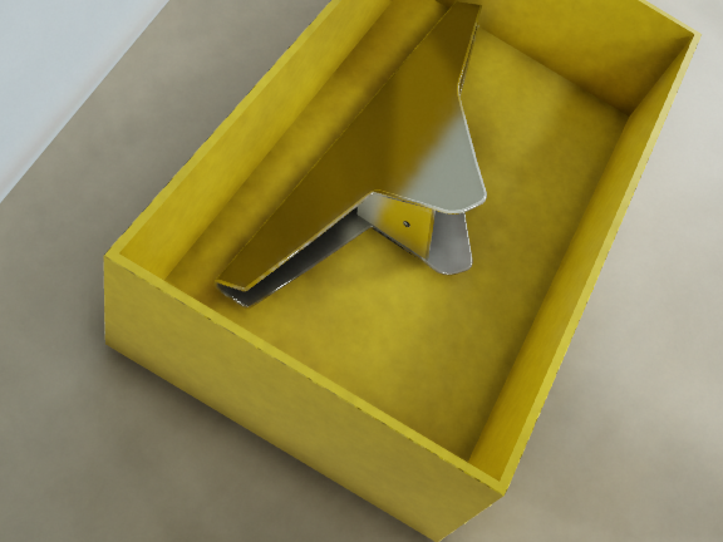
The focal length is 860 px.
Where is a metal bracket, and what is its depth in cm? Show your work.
Position in the image: (424, 193)
Edges: (338, 138), (471, 253)
Size in the image = sqrt((471 - 338)**2 + (253 - 138)**2) = 176 px
True size ~ 7.0 cm
Depth = focal length * true size / size in the image = 860 * 7.0 / 176 = 34.2 cm
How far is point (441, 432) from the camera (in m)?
0.305
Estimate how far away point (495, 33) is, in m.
0.412
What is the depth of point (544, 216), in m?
0.367
